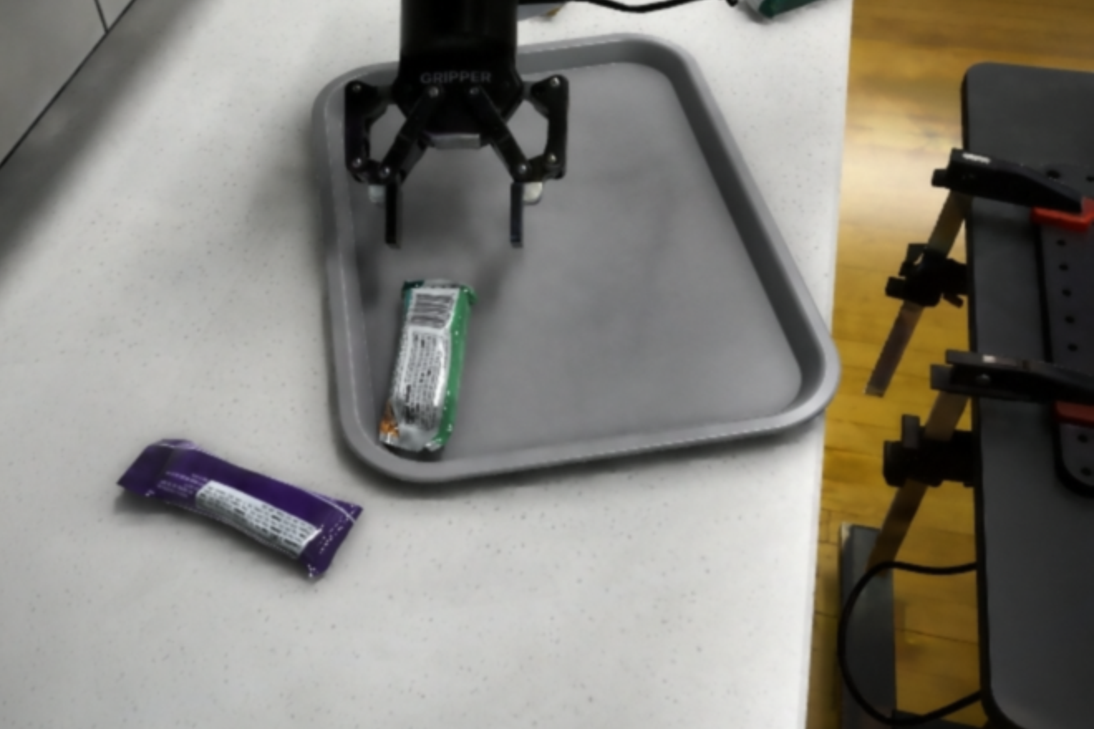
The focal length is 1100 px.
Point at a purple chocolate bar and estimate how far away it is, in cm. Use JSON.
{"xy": [289, 512], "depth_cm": 61.4}
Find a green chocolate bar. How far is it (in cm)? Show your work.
Position in the image: (425, 368)
Endpoints: (396, 359), (462, 371)
Span in the image = sqrt((462 - 396)^2 + (371 - 359)^2) = 67 px
True span: about 4.1 cm
Distance from the camera = focal length * true span / span in the image = 1100 * 4.1 / 67 = 67.3 cm
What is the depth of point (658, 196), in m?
0.792
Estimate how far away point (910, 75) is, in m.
2.266
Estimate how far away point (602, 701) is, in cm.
55.5
